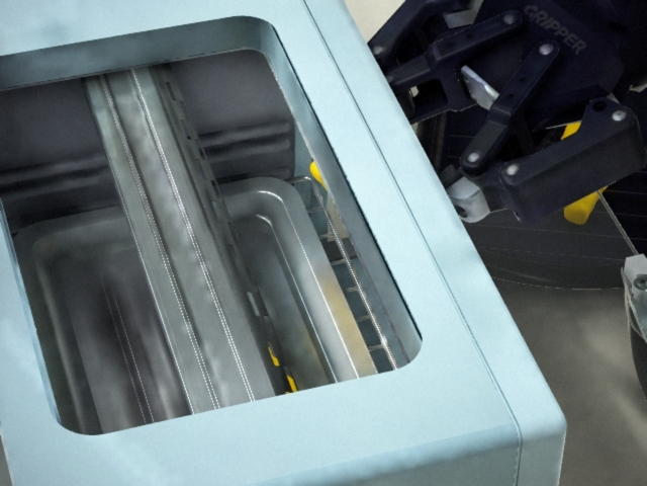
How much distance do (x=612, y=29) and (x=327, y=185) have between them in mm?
142

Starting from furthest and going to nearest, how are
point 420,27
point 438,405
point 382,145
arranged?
point 420,27, point 382,145, point 438,405

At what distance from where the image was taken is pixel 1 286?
0.631 m

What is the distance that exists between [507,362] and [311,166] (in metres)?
0.185

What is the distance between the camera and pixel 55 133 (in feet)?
2.559

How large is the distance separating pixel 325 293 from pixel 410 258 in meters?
0.128

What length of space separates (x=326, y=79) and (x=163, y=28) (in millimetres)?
76

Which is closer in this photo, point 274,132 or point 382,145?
point 382,145

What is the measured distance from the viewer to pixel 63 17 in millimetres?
743

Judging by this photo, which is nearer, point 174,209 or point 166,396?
point 174,209

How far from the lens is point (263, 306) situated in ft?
2.161

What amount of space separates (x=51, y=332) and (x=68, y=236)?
6.1 cm

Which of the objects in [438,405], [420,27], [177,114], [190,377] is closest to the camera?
[438,405]

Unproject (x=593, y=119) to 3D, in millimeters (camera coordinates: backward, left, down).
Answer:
(-719, -108, -49)

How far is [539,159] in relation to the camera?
71.7 centimetres

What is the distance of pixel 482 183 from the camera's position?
727 millimetres

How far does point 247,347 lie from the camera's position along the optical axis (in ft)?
2.098

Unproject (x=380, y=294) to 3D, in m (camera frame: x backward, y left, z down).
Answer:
(-0.654, -0.021, 0.019)

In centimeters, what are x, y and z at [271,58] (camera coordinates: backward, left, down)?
(-75.2, 2.2, -7.7)

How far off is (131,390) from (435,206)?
162mm

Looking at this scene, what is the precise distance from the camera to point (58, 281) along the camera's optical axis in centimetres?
78.7

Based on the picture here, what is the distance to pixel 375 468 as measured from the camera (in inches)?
22.69

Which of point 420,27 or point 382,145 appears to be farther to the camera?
point 420,27
